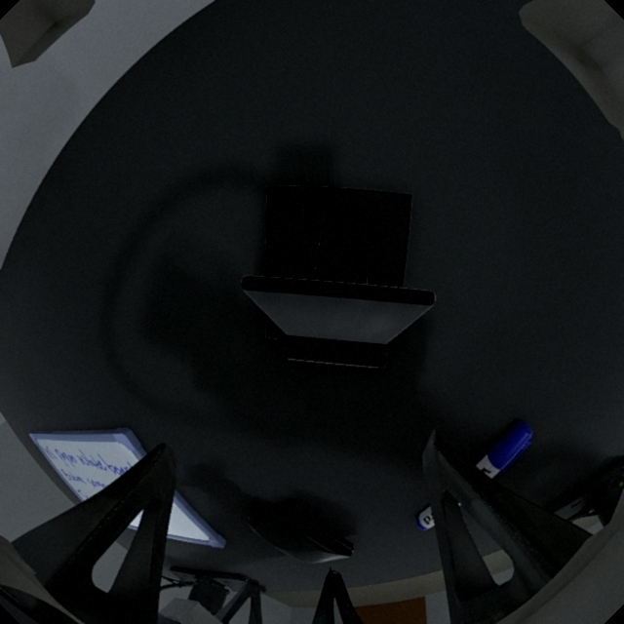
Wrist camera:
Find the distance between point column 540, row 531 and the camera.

1.5 inches

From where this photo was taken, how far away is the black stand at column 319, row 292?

3.2 inches

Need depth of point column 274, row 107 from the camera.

5.1 inches

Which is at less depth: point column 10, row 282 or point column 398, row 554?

Point column 10, row 282

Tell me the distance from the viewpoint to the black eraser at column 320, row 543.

8.5 inches

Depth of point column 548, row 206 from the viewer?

4.9 inches

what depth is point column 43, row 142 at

4.9 inches

